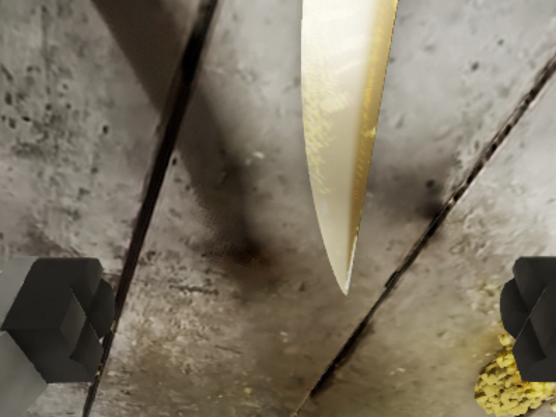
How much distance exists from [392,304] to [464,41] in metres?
0.094

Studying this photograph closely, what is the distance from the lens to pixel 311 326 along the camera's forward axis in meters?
0.186

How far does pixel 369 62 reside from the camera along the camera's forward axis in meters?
0.124

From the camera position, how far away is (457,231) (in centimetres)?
15.8

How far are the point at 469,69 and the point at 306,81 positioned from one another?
4.3 cm

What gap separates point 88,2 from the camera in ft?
0.407

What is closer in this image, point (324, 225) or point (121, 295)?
point (324, 225)

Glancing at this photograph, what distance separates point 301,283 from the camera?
17.3 cm

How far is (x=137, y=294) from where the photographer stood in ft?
0.590

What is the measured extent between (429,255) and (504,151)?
42mm

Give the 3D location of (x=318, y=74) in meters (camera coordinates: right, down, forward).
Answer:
(0.010, -0.034, 0.127)

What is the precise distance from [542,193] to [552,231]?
0.016m

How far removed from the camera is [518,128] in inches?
5.37

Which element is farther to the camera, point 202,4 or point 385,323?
point 385,323

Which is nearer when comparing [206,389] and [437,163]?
[437,163]

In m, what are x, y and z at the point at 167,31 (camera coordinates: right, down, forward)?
(-0.027, -0.044, 0.127)

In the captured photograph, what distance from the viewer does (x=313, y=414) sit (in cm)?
21.8
